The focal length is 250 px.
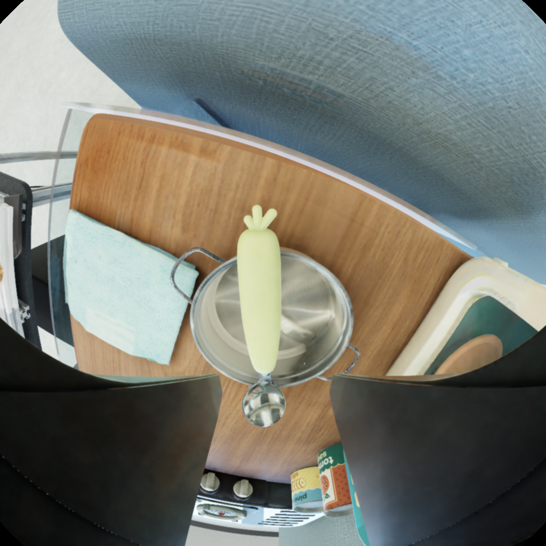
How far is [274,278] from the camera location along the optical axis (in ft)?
0.394

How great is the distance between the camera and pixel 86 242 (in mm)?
150

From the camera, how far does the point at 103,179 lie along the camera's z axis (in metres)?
0.143

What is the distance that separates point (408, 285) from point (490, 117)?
0.141 meters

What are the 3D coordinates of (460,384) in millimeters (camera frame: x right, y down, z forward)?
(27, 16, 27)

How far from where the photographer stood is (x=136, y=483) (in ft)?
0.095

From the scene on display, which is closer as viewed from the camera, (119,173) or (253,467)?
(119,173)

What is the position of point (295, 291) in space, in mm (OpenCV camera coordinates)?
(15, 12, 172)

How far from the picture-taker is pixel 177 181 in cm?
14.6

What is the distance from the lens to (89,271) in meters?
0.160

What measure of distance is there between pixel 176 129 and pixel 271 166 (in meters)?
0.065

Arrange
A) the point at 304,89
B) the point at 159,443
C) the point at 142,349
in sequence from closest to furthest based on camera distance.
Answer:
the point at 159,443 → the point at 304,89 → the point at 142,349

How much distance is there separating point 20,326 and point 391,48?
1.519 feet

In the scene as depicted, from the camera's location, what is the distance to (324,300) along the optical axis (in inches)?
6.86

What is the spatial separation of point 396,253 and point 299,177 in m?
0.084

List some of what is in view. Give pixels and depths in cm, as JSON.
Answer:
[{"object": "spoon", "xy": [261, 293], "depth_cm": 12.2}, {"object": "light blue cloth", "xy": [142, 297], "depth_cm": 16.8}]

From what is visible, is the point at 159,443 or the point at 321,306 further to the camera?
the point at 321,306

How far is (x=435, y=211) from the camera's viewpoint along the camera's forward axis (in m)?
0.302
